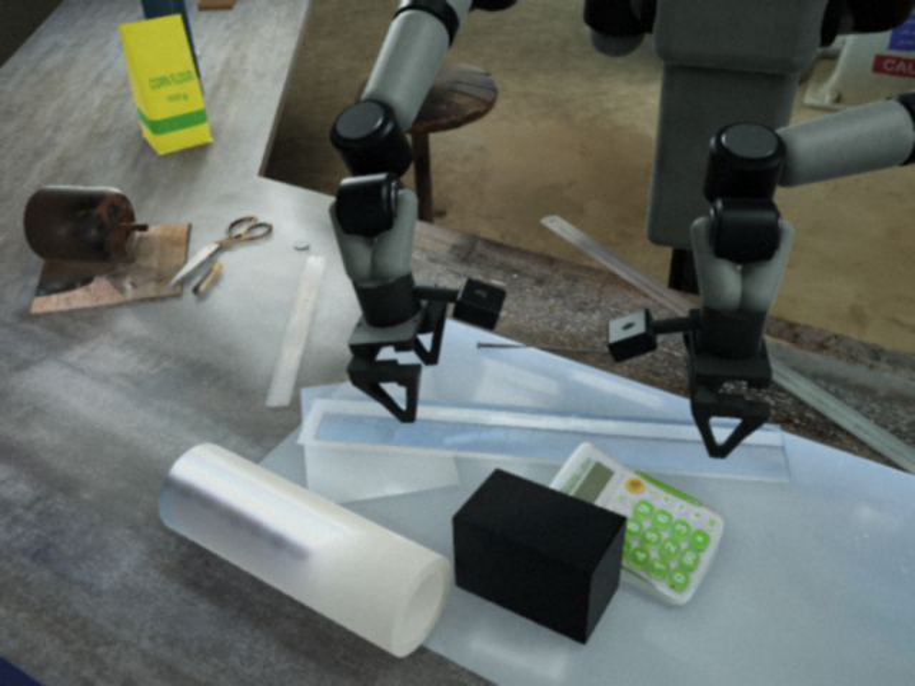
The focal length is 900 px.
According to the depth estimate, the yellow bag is 1430 mm from the camera.
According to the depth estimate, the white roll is 756 mm from the camera.
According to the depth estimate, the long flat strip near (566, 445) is 904 mm from the camera.
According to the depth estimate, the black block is 710 mm from the camera.
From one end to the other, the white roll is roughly 267 mm.
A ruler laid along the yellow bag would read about 206 mm.
